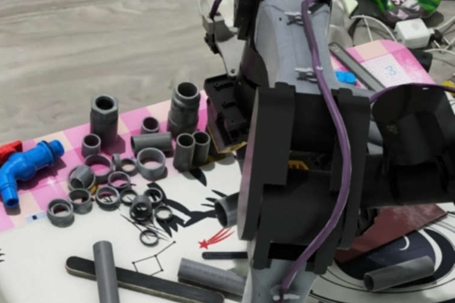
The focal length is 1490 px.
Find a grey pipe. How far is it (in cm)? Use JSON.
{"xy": [106, 250], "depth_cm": 161.1}
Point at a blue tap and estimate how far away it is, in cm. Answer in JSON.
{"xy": [44, 156], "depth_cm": 169.4}
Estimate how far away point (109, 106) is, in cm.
173.0
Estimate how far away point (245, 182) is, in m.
1.202
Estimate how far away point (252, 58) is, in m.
1.425
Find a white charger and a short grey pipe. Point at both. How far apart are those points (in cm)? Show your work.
White charger: at (410, 33), depth ≈ 231.4 cm
Short grey pipe: at (187, 145), depth ≈ 172.6 cm
Offset in the image plane ≈ 42.6 cm
Depth offset = 231.4 - 172.6 = 58.8 cm
Distance = √(offset in the image plane² + depth offset²) = √(42.6² + 58.8²) = 72.6 cm
